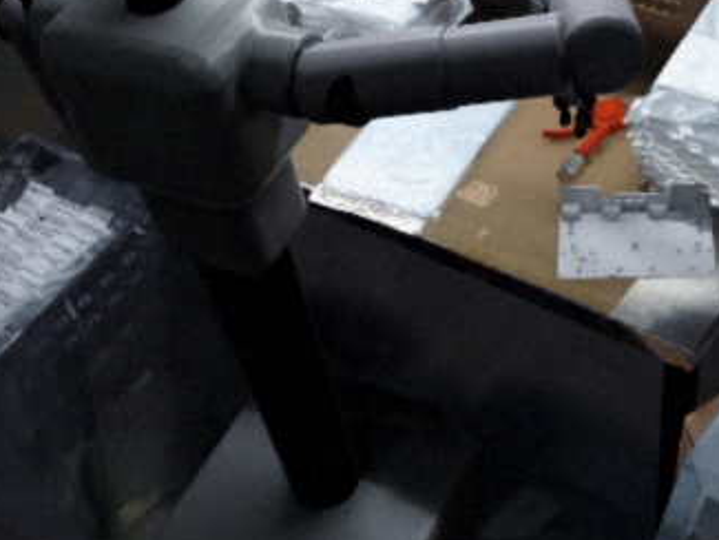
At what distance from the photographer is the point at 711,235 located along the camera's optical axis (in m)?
1.633

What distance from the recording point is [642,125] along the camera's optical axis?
1.644m

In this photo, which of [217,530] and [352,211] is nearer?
[352,211]

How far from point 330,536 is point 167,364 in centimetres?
55.9

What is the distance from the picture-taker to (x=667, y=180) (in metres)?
1.682

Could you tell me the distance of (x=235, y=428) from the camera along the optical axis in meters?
2.178

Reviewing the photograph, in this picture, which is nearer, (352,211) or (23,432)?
(352,211)

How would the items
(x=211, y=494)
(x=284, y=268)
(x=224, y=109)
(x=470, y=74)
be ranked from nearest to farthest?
(x=470, y=74)
(x=224, y=109)
(x=284, y=268)
(x=211, y=494)

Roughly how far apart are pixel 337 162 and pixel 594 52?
764 millimetres

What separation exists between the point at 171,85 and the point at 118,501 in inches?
50.69

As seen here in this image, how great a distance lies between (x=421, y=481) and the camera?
202.4cm

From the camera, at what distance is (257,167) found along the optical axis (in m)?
1.373

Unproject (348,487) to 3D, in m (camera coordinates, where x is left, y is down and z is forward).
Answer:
(0.020, 0.386, 2.008)

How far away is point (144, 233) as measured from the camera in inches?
83.90

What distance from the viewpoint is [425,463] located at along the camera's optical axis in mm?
2048

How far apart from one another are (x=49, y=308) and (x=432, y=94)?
3.314 ft

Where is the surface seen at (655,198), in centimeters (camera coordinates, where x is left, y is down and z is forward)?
(-43.4, -10.5, 166.6)
